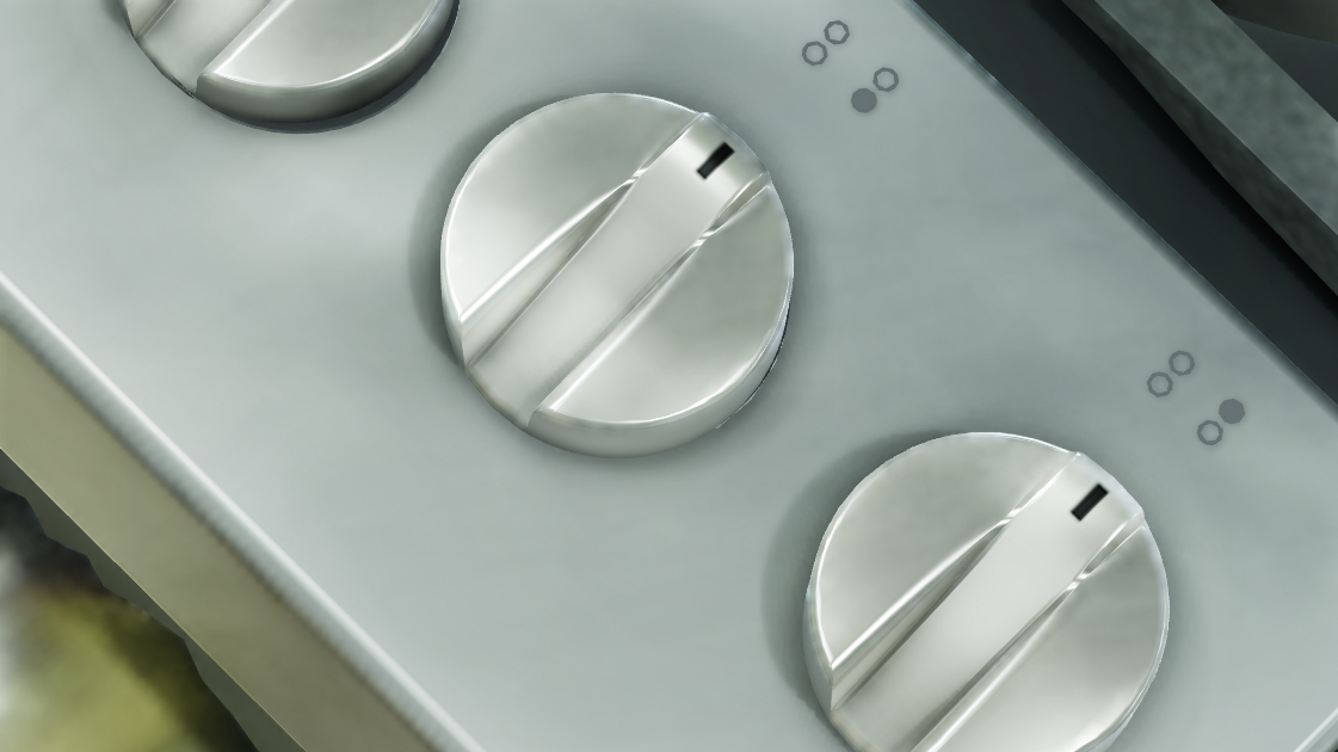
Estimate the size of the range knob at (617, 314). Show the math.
Actual size ≈ 5.4 cm
Endpoints: (617, 93), (617, 458)
Size in pixels = 458 - 93 = 365 px
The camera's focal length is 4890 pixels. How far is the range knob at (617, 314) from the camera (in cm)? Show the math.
Distance from the camera = focal length × actual size / size in pixels = 4890 × 5.4 / 365 = 72.3 cm
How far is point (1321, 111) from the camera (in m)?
0.746
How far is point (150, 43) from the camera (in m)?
0.743
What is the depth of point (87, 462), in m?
0.750
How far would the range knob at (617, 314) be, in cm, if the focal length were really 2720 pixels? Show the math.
Distance from the camera = focal length × actual size / size in pixels = 2720 × 5.4 / 365 = 40.2 cm
